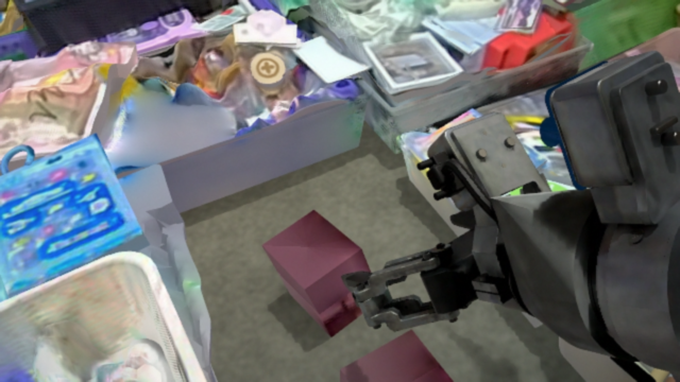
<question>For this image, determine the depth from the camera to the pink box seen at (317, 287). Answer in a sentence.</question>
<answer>The camera is separated from the pink box seen at (317, 287) by 48.6 centimetres.</answer>
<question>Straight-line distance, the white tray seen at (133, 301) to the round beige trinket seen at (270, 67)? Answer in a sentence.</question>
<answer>Measured point to point, the white tray seen at (133, 301) and the round beige trinket seen at (270, 67) are 40.0 centimetres apart.</answer>
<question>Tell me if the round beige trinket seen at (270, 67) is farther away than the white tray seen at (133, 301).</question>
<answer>Yes.</answer>
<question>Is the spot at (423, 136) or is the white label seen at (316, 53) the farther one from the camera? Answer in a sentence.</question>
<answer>Looking at the spot at (423, 136) and the white label seen at (316, 53), the one further back is the white label seen at (316, 53).</answer>
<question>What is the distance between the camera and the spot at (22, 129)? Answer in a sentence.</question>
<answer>In camera coordinates, the spot at (22, 129) has a depth of 56.0 centimetres.</answer>
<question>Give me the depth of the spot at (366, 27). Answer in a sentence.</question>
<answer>From where the picture was taken, the spot at (366, 27) is about 72.2 centimetres away.</answer>
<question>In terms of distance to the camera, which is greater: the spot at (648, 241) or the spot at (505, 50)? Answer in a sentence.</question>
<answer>Out of the spot at (648, 241) and the spot at (505, 50), the one further from the camera is the spot at (505, 50).</answer>
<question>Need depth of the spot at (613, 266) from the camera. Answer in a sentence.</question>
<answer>The estimated depth of the spot at (613, 266) from the camera is 22.7 centimetres.</answer>
